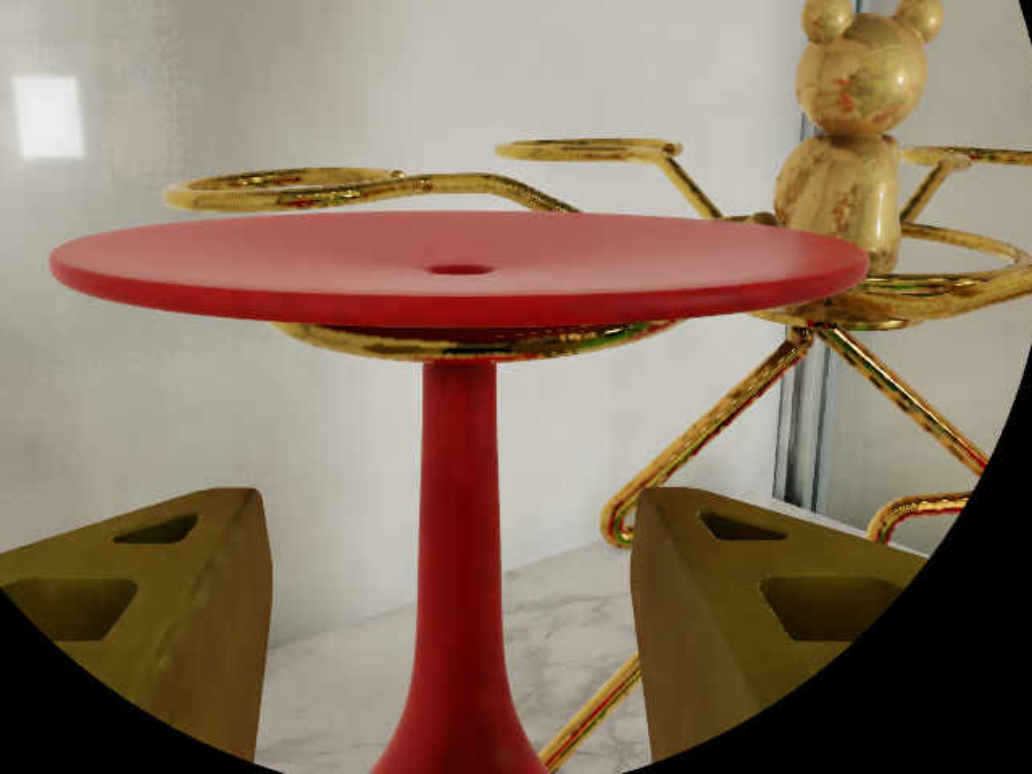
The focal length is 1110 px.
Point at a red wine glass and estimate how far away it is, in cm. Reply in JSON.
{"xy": [499, 268], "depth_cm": 11.0}
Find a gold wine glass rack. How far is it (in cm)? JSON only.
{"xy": [866, 95], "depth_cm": 18.7}
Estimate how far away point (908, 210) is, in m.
0.237
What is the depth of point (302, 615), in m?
0.653
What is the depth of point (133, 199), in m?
0.537
